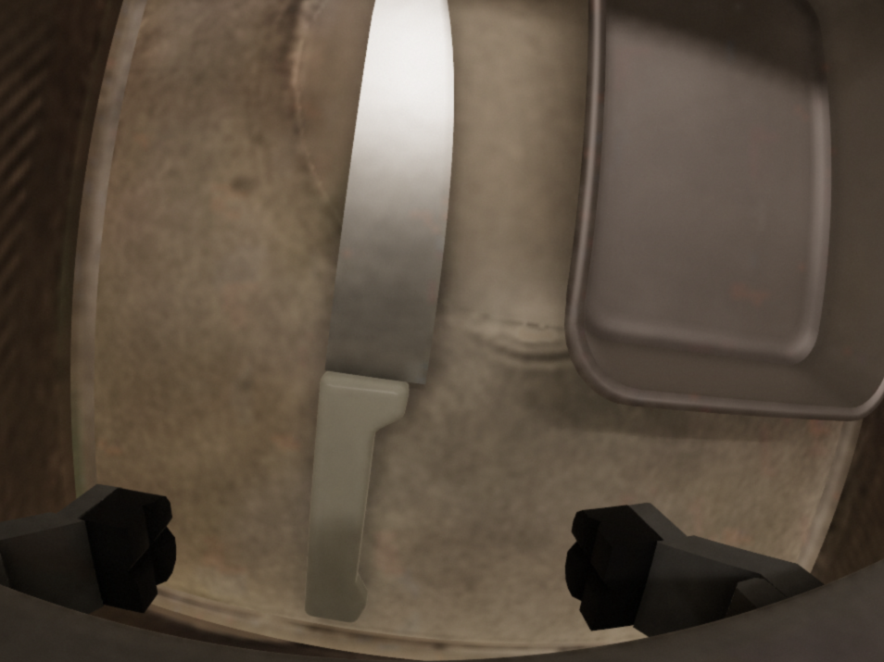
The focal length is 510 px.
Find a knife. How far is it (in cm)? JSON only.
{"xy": [368, 293], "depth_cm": 20.4}
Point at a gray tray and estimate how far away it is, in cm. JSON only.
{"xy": [751, 290], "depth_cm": 19.9}
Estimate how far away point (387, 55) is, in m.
0.196
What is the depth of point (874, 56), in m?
0.146
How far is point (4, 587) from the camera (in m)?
0.037
